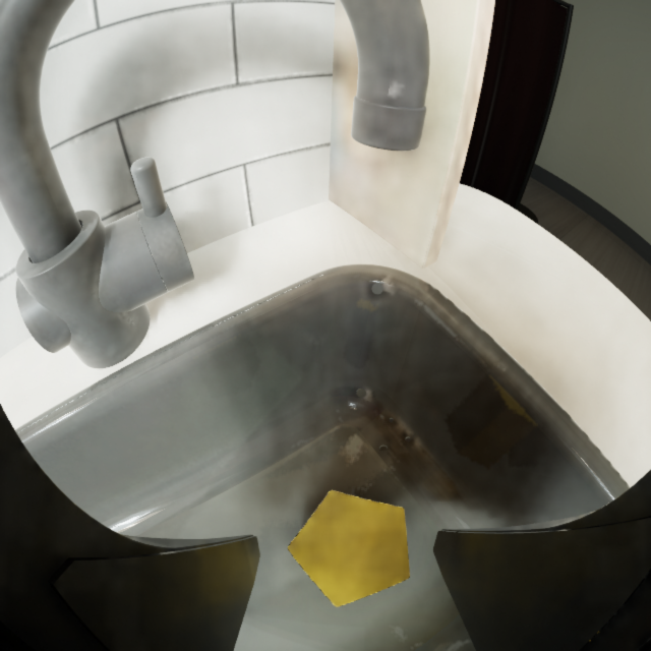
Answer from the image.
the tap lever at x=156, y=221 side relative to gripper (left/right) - left
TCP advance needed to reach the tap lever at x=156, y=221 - 11 millimetres
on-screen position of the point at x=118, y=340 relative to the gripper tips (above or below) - above
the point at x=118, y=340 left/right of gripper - left
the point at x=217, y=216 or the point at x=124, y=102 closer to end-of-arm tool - the point at x=217, y=216
